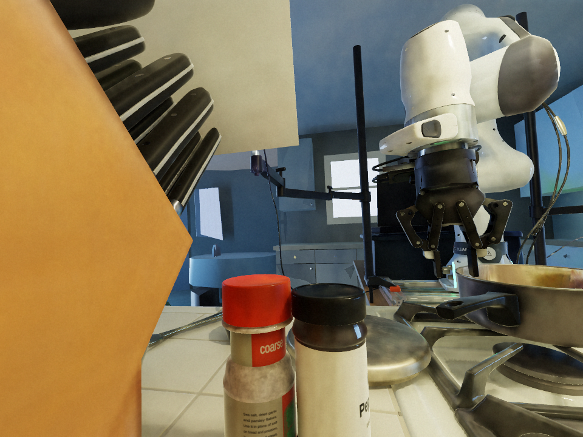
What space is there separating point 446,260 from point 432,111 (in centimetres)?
84.8

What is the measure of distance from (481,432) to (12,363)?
26.5cm

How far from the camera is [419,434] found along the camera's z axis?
18.8 cm

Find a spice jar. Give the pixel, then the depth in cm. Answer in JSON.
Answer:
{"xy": [255, 381], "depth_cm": 13.9}

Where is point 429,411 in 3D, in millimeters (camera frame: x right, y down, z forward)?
(112, 158, 213)

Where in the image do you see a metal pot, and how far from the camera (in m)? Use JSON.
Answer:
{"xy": [526, 298], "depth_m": 0.281}

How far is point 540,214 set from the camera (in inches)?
36.04

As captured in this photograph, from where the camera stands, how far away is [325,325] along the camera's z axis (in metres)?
0.134

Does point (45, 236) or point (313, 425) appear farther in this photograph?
point (313, 425)

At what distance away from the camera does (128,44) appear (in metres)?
0.164

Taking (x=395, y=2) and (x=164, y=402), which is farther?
(x=395, y=2)

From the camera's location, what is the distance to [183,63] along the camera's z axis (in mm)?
176

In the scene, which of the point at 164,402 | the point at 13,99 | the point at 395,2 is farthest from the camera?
the point at 395,2

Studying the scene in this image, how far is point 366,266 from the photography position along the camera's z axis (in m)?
1.024

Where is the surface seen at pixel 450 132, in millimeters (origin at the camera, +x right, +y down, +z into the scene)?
(201, -109, 332)

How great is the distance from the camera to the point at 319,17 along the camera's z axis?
1.650 meters

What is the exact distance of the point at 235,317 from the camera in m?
0.142

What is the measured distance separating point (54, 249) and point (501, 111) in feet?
1.704

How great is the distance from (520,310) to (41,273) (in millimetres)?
389

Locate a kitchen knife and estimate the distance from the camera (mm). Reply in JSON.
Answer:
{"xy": [135, 93], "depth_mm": 132}
